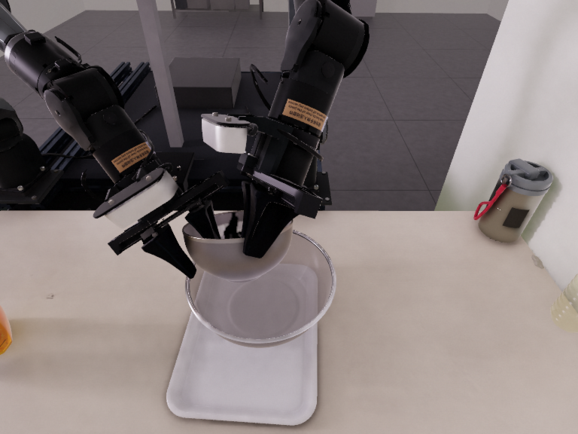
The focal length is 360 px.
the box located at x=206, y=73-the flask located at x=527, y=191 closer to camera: flask
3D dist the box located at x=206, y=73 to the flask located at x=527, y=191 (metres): 0.96
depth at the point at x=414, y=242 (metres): 0.70
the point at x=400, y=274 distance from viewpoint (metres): 0.64
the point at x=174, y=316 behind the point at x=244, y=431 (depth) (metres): 0.12
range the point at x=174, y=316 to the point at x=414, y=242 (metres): 0.45
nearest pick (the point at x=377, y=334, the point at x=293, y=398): point at x=293, y=398
